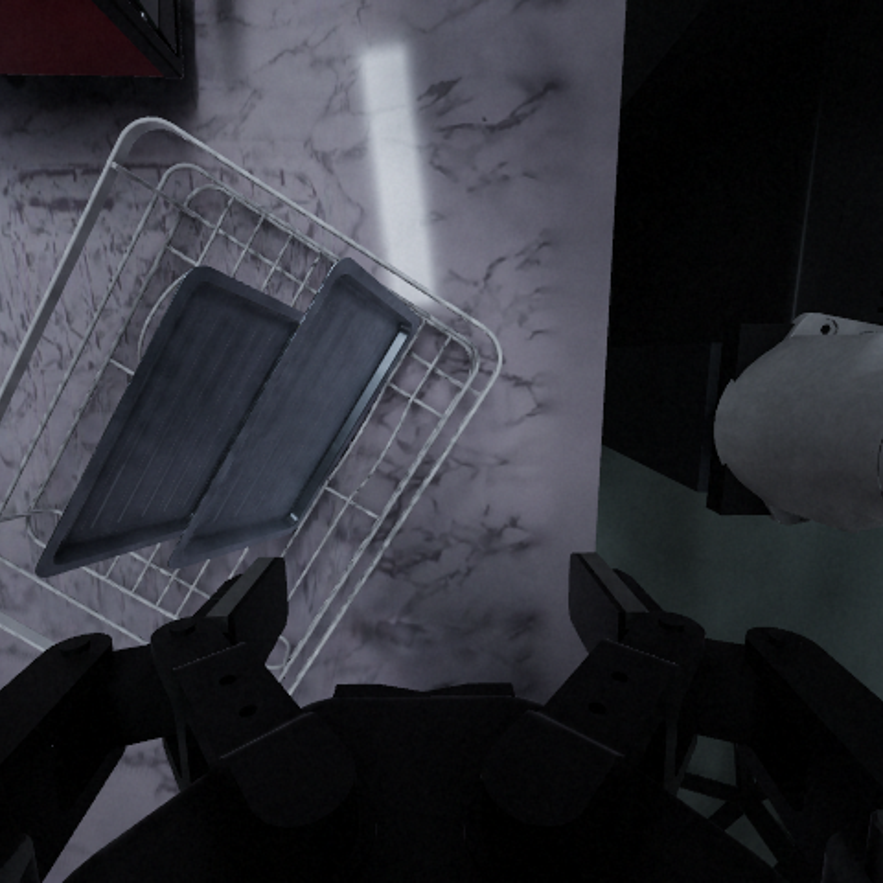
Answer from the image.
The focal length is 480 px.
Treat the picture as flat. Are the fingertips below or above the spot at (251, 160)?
below
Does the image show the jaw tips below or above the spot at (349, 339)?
below
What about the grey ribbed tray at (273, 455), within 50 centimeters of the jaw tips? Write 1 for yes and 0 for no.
1
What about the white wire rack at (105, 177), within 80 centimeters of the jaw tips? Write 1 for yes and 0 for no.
1
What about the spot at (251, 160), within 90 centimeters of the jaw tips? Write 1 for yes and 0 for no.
1
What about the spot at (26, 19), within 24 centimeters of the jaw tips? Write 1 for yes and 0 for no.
0
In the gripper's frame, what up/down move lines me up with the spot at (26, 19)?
up: 28.9 centimeters
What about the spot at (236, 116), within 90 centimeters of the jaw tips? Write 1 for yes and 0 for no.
1
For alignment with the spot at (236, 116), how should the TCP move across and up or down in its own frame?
left: 16.3 centimeters and up: 27.1 centimeters
